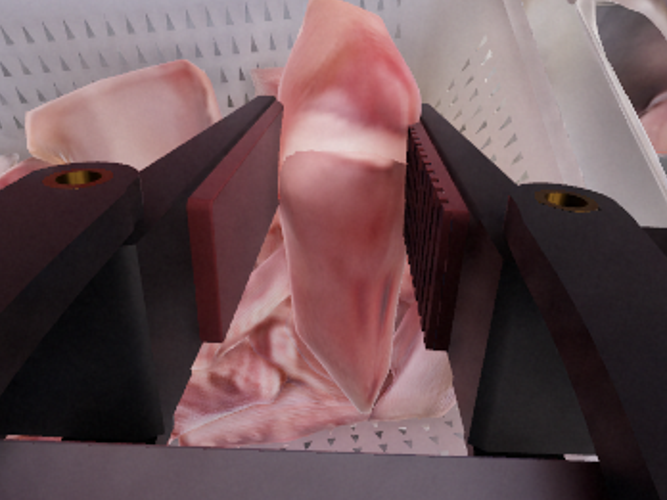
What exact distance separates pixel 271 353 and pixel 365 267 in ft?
0.447

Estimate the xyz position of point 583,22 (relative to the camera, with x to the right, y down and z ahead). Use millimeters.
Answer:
(96, -87, 178)

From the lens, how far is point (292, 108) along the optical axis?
0.357ft

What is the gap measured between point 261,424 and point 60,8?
219 mm

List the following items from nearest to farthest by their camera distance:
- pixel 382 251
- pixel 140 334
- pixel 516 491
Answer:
pixel 516 491 < pixel 140 334 < pixel 382 251

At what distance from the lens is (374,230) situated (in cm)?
9.9

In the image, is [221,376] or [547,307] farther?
[221,376]

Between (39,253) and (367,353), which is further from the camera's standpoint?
(367,353)

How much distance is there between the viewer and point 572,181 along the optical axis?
185 mm

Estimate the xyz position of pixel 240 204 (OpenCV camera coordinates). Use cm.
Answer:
(-1.4, -0.7, 7.4)

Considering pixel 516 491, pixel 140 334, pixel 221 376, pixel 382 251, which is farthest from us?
pixel 221 376

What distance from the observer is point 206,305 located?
65 mm

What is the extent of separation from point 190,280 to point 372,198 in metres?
0.049

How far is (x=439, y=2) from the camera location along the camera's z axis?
0.820 feet

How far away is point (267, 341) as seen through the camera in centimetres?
22.3

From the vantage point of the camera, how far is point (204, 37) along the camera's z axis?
254mm

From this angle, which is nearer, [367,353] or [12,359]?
[12,359]

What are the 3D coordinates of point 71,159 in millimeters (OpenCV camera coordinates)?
(-115, -40, 219)

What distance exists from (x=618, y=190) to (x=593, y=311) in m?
0.244

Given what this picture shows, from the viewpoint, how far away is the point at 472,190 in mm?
62

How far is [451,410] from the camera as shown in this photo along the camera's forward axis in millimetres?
221

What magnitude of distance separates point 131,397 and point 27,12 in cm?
25.8

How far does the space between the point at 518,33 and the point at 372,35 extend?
14.2cm
